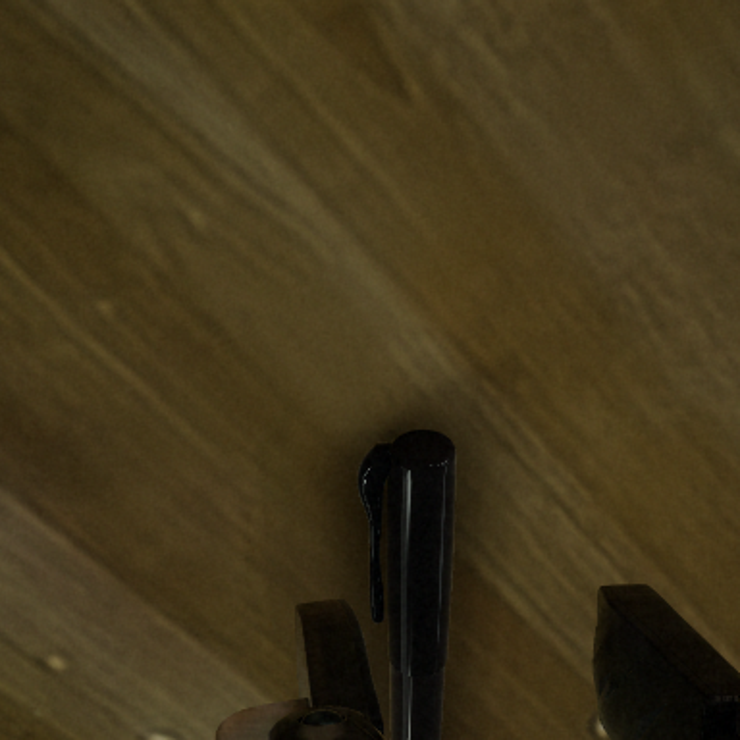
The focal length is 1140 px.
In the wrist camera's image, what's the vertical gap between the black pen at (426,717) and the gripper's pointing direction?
41 mm down.
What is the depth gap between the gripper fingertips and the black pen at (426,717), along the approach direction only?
About 57 mm.
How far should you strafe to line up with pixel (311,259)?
20 mm to the left.
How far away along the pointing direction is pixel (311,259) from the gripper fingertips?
About 35 mm.
